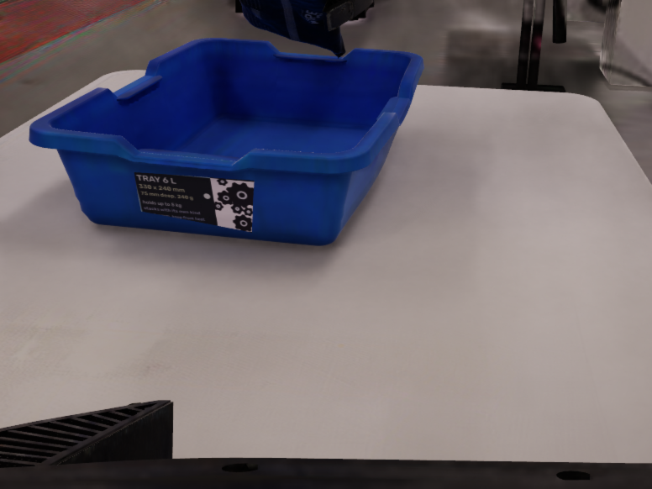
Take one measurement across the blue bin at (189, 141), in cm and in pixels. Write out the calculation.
Physical size ≈ 24.4 cm
Opposite edges: (31, 123), (388, 150)
Size in pixels = √((388 − 31)² + (150 − 123)²) = 358 px
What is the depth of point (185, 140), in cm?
73.7
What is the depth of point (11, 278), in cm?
50.5
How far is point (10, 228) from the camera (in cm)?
57.0
